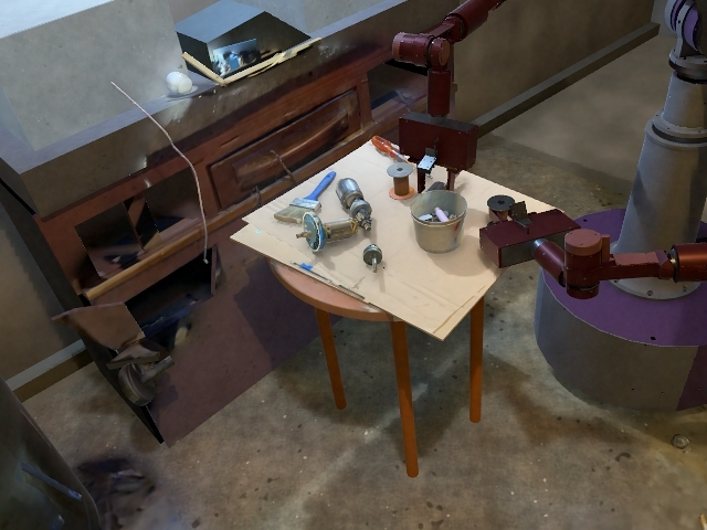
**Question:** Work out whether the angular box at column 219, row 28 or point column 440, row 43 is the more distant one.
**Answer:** The angular box at column 219, row 28

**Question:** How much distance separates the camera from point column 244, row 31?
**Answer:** 1.37 meters

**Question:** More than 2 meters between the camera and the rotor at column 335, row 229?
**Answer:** No

